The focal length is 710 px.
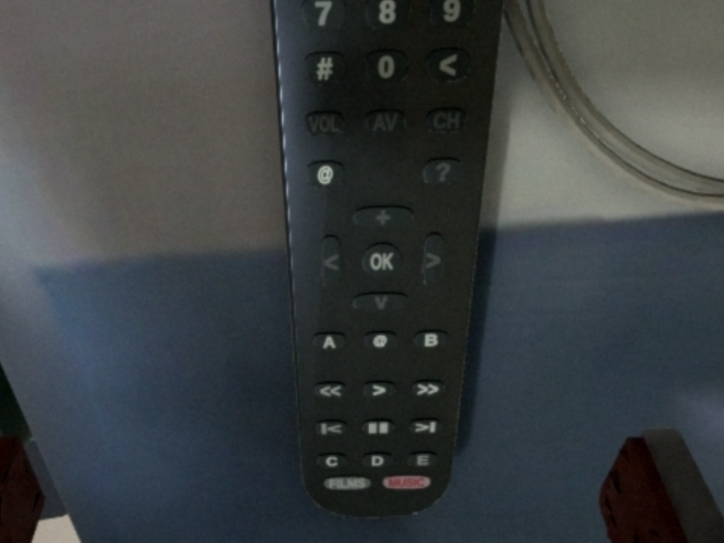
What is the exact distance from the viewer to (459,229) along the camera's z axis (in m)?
0.194

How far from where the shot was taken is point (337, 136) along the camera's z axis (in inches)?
7.13

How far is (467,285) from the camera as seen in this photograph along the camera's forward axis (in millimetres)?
202

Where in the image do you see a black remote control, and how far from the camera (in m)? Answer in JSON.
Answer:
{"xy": [380, 195], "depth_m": 0.189}

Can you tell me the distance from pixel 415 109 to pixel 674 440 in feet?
0.343

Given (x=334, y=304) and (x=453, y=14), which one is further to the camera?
(x=334, y=304)

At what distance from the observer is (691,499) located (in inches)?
3.70

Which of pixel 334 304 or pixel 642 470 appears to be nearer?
pixel 642 470

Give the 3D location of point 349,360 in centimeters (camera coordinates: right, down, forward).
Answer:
(-0.4, 2.7, 21.2)

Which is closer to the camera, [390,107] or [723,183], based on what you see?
[390,107]

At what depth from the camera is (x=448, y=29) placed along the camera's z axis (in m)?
0.171

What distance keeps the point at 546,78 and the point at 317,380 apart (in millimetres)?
105

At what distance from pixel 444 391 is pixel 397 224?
0.059 metres

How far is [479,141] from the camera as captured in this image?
18.3 centimetres

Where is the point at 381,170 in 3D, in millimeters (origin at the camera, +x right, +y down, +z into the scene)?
(5, -26, 186)

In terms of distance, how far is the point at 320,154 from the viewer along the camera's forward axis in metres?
0.183

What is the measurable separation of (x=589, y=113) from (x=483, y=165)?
0.034 meters

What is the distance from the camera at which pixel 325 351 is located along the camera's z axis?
21.0 centimetres
